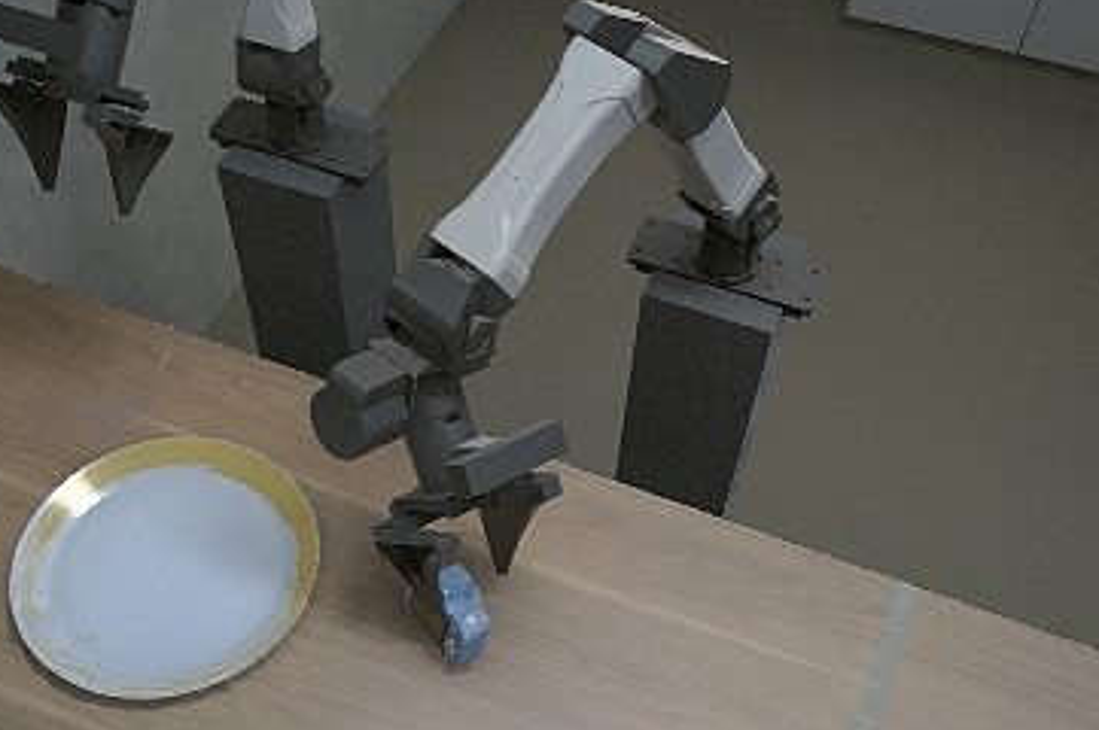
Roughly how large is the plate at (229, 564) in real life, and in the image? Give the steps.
Physical size ≈ 25.9 cm
Edge pixels: (15, 617), (313, 518)
Size in pixels = √((313 − 15)² + (617 − 518)²) = 314 px
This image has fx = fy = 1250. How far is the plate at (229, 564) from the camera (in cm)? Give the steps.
Depth = focal length × physical size ÷ size in pixels = 1250 × 25.9 ÷ 314 = 103.1 cm
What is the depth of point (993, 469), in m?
2.23
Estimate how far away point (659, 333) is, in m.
1.32
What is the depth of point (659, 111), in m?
0.95
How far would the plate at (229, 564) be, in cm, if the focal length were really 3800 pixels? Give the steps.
Depth = focal length × physical size ÷ size in pixels = 3800 × 25.9 ÷ 314 = 313.4 cm
